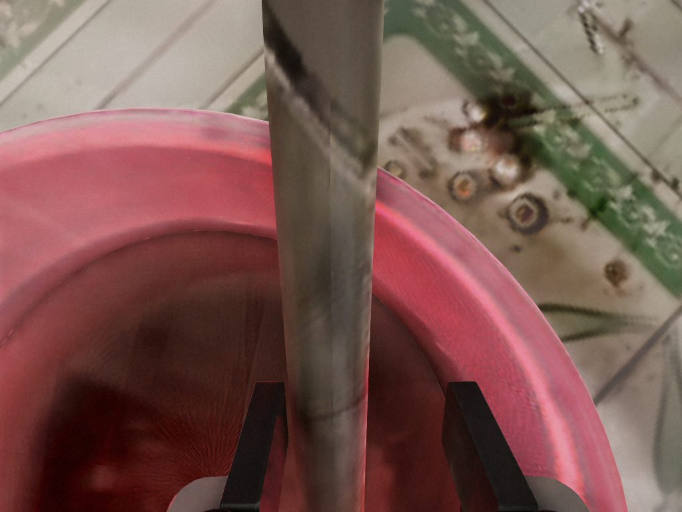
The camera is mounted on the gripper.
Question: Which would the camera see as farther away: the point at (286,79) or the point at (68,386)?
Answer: point at (68,386)

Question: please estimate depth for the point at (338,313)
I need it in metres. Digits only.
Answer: 0.101

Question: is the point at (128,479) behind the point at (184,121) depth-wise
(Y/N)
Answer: Y

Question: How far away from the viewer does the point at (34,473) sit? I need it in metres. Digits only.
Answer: 0.167

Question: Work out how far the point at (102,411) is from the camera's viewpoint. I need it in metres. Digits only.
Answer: 0.168

